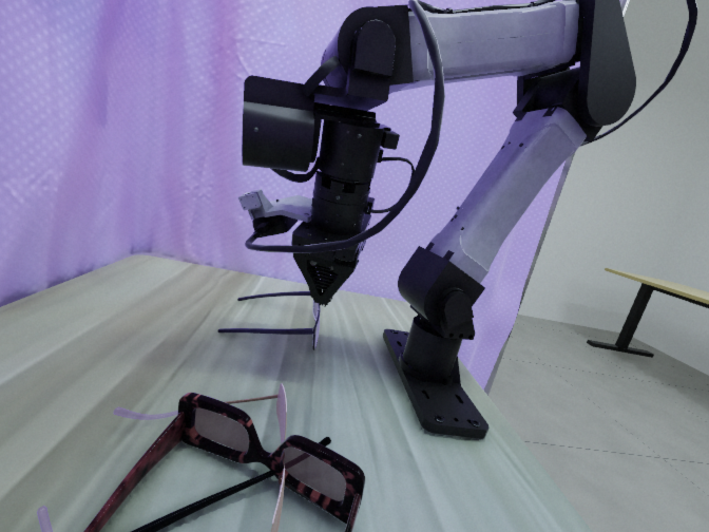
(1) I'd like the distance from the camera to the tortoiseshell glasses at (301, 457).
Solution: roughly 8.8 in
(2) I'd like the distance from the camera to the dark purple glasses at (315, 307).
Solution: roughly 20.3 in
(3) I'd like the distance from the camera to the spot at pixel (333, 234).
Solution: roughly 12.6 in
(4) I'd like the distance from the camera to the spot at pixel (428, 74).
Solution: roughly 11.1 in
